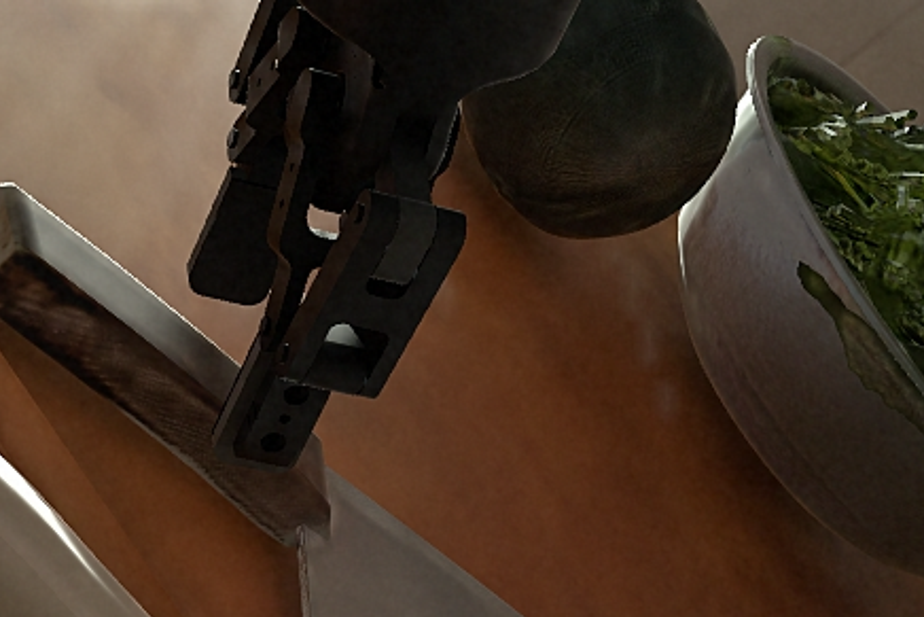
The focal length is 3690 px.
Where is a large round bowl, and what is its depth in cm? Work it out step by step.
Location: (872, 478)
Endpoints: (746, 93), (911, 574)
Span in pixels = √((911 − 746)² + (574 − 93)²) = 509 px
Physical span ≈ 18.7 cm
Depth = focal length × physical span ÷ span in pixels = 3690 × 18.7 ÷ 509 = 135.6 cm
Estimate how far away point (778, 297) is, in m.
1.317
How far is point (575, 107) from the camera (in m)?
1.257
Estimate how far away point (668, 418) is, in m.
1.307
